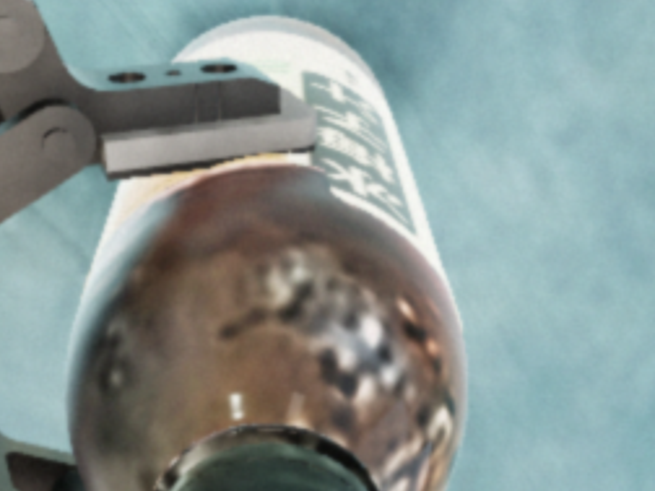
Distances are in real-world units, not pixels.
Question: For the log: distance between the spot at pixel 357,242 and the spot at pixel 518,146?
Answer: It's about 0.158 m.

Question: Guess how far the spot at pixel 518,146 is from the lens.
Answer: Maybe 0.314 m.

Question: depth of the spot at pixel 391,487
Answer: About 0.156 m from the camera.

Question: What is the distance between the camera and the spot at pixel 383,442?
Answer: The depth is 0.153 m.

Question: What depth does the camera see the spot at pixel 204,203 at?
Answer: Estimated at 0.172 m.

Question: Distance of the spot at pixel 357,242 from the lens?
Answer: Somewhere near 0.166 m.

